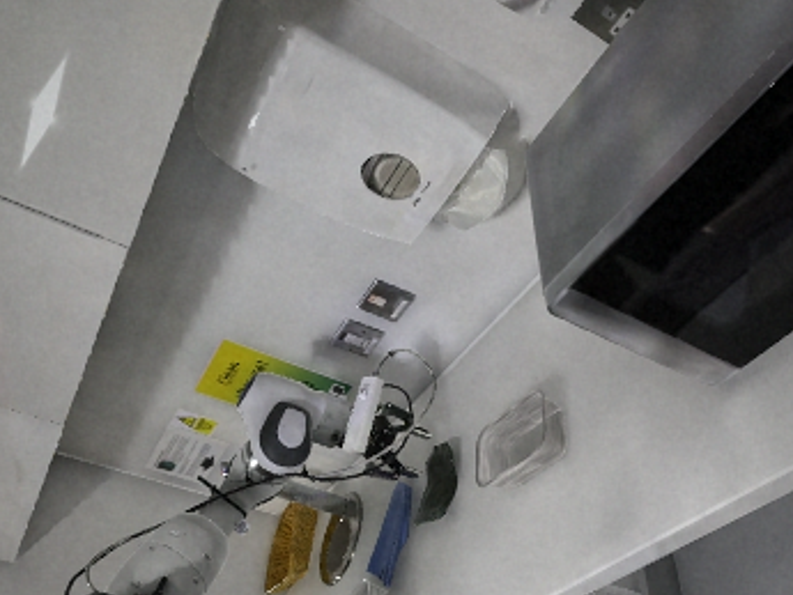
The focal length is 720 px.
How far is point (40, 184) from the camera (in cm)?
82.0
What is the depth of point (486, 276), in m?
1.307
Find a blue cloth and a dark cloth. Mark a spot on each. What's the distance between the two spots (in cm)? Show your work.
Blue cloth: pixel (396, 518), depth ~ 141.9 cm
Dark cloth: pixel (444, 462), depth ~ 133.2 cm
Difference in the image plane ~ 15.4 cm
Depth difference = 141.9 - 133.2 = 8.7 cm
Total distance = sqrt(difference in the image plane**2 + depth difference**2) = sqrt(15.4**2 + 8.7**2) = 17.7 cm
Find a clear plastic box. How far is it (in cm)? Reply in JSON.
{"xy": [532, 442], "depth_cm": 112.9}
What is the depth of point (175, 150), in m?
1.113
